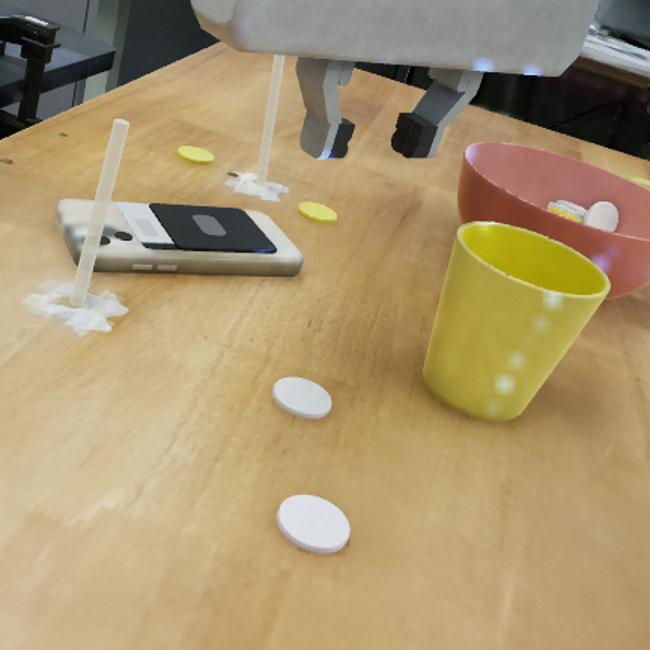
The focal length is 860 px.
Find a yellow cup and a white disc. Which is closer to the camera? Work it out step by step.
Yellow cup: pixel (522, 330), depth ≈ 40.6 cm
White disc: pixel (304, 518), depth ≈ 34.2 cm
Comparison: 34.2 < 40.6
Closer: white disc
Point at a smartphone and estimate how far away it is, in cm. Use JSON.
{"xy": [140, 229], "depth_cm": 50.9}
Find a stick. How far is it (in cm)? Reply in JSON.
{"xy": [271, 119], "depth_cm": 63.5}
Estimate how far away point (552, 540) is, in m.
0.374
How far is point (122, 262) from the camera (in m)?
0.481
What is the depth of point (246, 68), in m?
0.970
